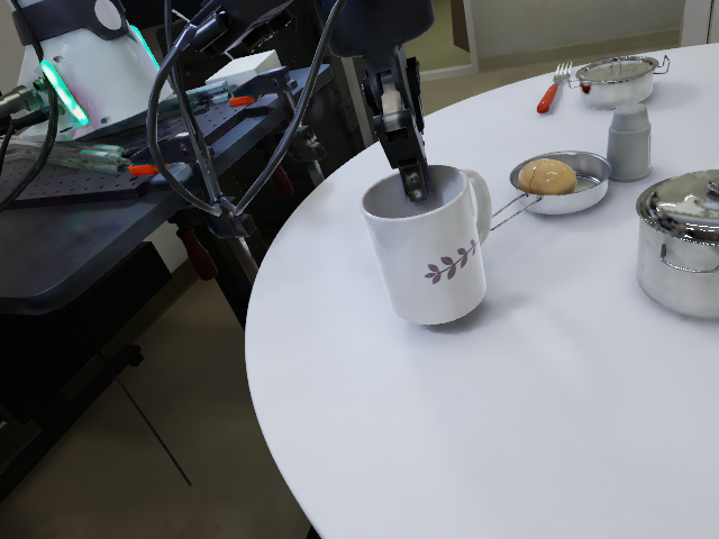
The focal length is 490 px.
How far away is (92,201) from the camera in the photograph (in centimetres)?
54.9

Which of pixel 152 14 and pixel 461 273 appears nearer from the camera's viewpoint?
pixel 461 273

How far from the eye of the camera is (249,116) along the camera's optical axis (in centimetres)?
66.4

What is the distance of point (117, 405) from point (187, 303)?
0.503 meters

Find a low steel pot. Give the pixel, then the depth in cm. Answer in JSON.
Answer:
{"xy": [633, 93], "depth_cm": 64.1}

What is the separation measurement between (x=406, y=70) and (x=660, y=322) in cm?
25.3

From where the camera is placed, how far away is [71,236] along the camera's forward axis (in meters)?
0.482

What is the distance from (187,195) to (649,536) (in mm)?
319

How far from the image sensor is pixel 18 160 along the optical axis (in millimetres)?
798

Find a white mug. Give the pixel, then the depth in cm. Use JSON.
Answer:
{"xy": [426, 239], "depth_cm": 33.6}

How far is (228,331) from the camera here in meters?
1.748

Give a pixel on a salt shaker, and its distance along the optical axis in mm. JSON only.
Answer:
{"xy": [621, 155], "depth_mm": 494}

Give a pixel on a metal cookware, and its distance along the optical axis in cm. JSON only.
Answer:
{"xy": [707, 203], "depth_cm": 31.7}

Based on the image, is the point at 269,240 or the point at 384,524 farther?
the point at 269,240

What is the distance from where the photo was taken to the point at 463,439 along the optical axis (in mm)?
317

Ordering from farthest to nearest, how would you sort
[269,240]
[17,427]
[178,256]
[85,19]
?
[269,240], [178,256], [17,427], [85,19]

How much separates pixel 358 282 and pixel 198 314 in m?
1.536

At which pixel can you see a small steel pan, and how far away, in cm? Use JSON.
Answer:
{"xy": [594, 173], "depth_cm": 52.5}

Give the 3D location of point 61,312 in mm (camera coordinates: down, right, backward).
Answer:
(86, -594, -990)

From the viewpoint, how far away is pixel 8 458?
4.922 feet

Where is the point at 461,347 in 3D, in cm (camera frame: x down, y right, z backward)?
(6.1, 7.9, -38.2)

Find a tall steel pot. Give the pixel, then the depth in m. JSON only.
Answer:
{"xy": [704, 267], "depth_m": 0.317}

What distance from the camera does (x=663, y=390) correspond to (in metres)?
0.307
